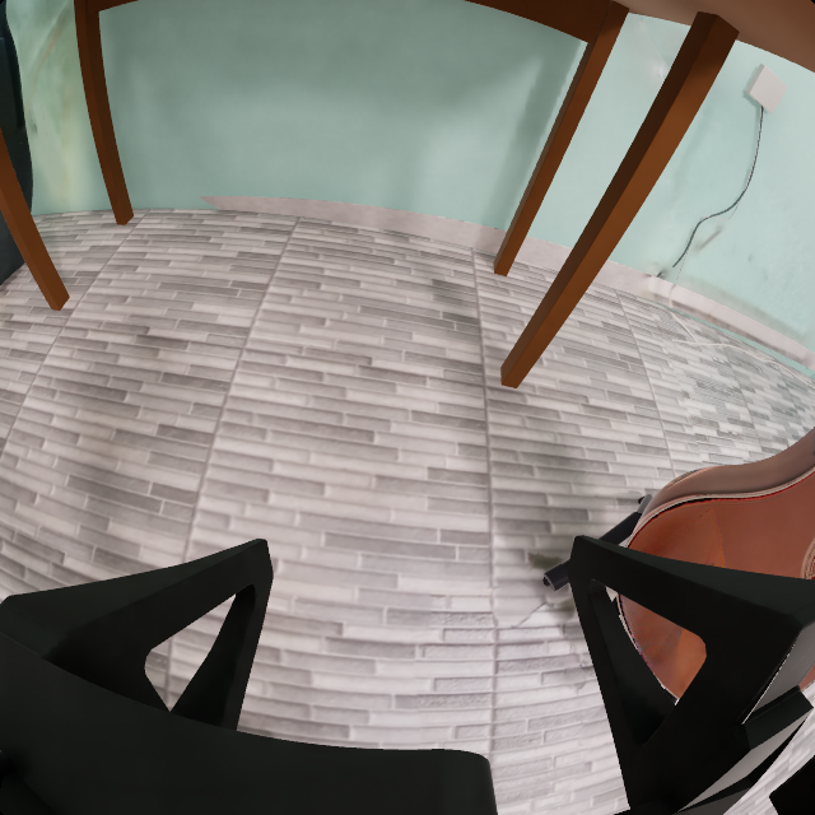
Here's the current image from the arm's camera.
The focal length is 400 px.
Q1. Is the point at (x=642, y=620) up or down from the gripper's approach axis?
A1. down

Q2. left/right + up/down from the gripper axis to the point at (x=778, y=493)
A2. 30.0 cm to the right; 5.3 cm down

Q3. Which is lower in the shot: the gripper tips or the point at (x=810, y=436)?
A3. the gripper tips

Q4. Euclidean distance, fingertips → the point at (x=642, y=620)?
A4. roughly 38.2 cm

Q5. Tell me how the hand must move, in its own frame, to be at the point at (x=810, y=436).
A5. 35.3 cm to the right; 1.0 cm down; 11.4 cm forward

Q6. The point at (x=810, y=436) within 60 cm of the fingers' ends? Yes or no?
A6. yes

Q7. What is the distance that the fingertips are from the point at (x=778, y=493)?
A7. roughly 32.1 cm

